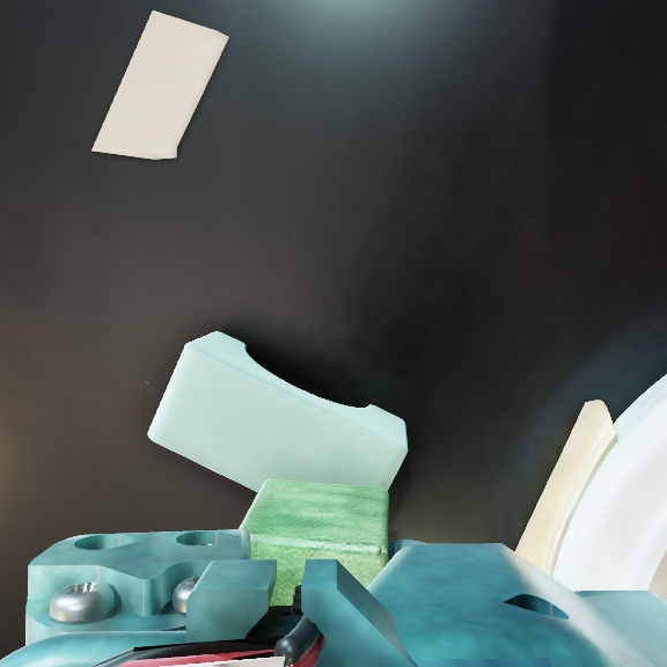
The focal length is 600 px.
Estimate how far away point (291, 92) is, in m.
0.167
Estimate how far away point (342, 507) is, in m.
0.125
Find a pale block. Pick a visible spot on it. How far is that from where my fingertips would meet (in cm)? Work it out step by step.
Where the fingertips would meet: at (324, 556), depth ≈ 13.6 cm
Pale block: at (291, 442), depth ≈ 14.9 cm
Forward = object depth - fingertip depth = 14.9 - 13.6 = 1.3 cm
Right of the fingertips ≈ -0.8 cm
Down from the fingertips ≈ -2.3 cm
Total distance = sqrt(forward^2 + right^2 + down^2) = sqrt(1.3^2 + (-0.8)^2 + (-2.3)^2) = 2.8 cm
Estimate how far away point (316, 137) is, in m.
0.168
